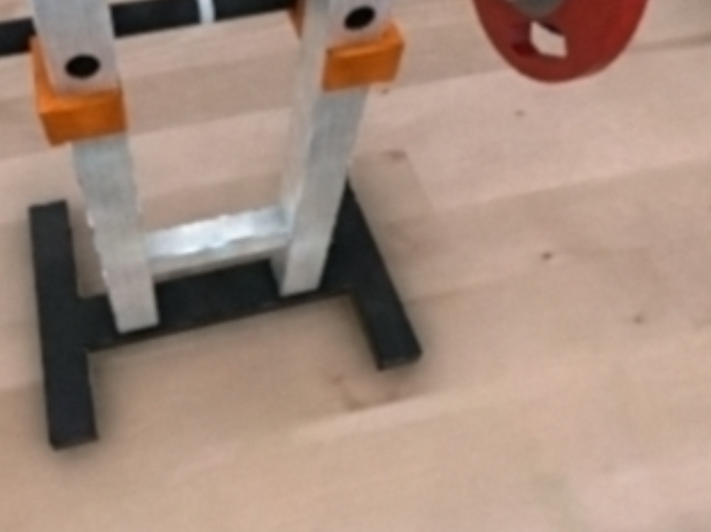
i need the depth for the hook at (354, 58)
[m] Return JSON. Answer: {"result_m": 0.216}
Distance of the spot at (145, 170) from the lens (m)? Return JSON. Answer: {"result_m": 0.408}
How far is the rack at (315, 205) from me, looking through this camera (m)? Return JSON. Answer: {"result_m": 0.302}
